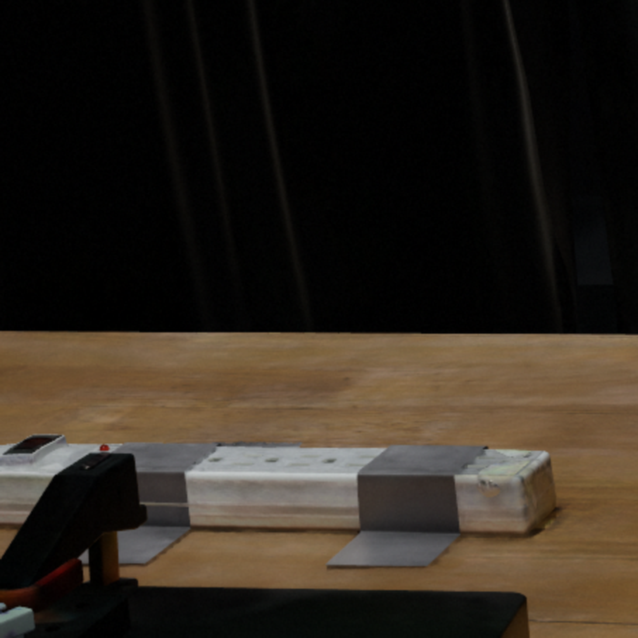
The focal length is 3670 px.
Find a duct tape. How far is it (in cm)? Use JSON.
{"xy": [389, 489], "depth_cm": 163.2}
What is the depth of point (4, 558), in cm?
130.7
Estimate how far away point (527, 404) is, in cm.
183.4
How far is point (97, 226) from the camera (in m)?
2.128
